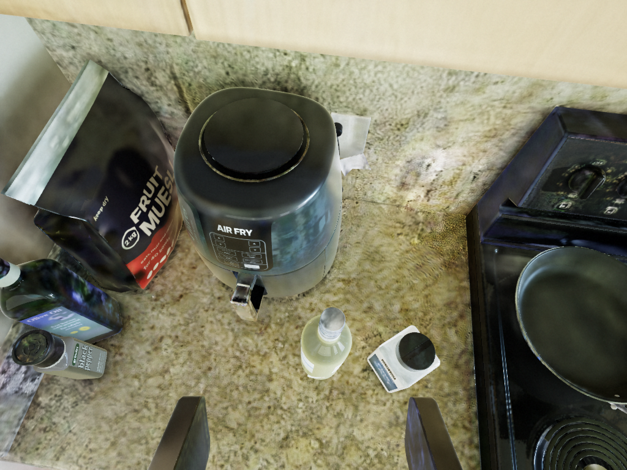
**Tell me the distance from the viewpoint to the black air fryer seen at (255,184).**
47.5 cm

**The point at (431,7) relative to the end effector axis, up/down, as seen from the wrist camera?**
12.9 cm up

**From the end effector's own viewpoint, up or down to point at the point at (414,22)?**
up

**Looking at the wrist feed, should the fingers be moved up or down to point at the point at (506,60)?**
up

